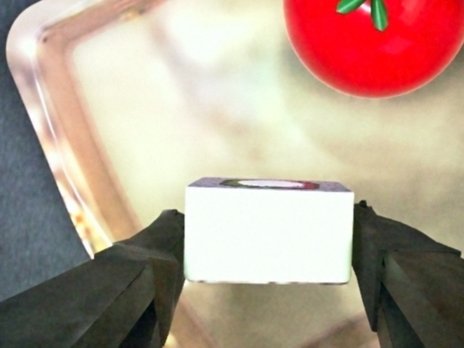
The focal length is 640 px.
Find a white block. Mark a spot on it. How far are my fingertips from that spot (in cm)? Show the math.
Where the fingertips would meet: at (269, 226), depth ≈ 16.2 cm
White block: at (292, 229), depth ≈ 13.7 cm
Ahead = object depth − fingertip depth = 13.7 − 16.2 = -2.5 cm
Right of the fingertips ≈ 0.5 cm
Down from the fingertips ≈ -0.1 cm
Total distance = √(ahead² + right² + down²) = √((-2.5)² + 0.5² + (-0.1)²) = 2.6 cm
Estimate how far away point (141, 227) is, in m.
0.202
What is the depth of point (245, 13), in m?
0.198
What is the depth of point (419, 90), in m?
0.201
